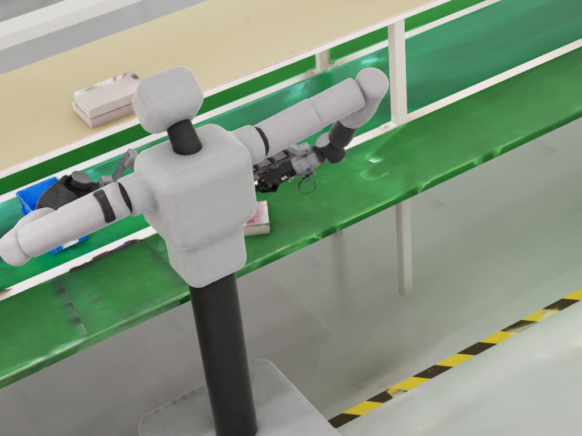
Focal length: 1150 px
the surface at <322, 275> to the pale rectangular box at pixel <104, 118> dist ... 4.7 feet
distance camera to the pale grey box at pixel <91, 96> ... 10.4 feet
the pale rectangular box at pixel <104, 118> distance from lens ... 10.4 feet
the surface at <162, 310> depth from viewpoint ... 10.4 feet
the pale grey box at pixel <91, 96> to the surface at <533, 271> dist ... 6.2 feet
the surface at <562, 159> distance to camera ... 15.8 feet
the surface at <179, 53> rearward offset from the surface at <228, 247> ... 1.6 feet
